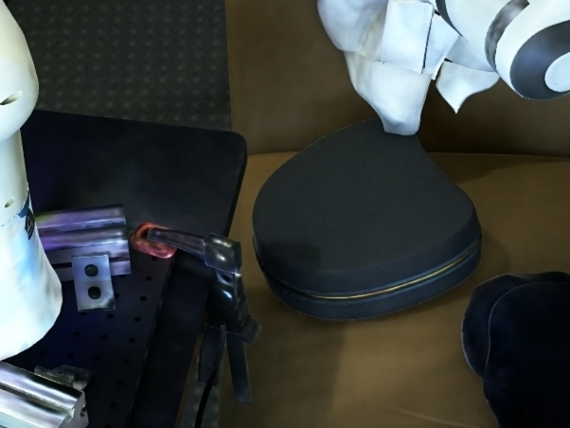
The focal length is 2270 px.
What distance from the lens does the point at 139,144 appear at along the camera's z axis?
2.25 metres

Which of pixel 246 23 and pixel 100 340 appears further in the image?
pixel 246 23

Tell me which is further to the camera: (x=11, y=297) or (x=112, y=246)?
(x=112, y=246)

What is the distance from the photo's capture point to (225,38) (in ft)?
11.37

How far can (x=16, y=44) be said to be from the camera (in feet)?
5.63

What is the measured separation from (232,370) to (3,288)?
36.5cm

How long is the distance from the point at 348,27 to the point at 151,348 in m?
0.56

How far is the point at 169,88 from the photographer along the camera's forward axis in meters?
3.39

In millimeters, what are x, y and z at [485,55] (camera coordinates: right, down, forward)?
(185, -146, 2090)

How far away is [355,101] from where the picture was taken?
8.537ft

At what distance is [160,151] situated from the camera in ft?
7.34

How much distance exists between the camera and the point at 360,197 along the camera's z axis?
7.983 ft

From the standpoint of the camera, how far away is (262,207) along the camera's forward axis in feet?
8.05

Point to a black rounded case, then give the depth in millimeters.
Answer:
(396,224), 2400 millimeters

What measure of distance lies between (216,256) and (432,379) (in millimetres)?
370

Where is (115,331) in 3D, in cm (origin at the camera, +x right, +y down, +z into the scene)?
(-15.3, 10.7, 205.8)

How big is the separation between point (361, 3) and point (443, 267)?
0.969 ft

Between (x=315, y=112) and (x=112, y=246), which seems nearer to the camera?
(x=112, y=246)
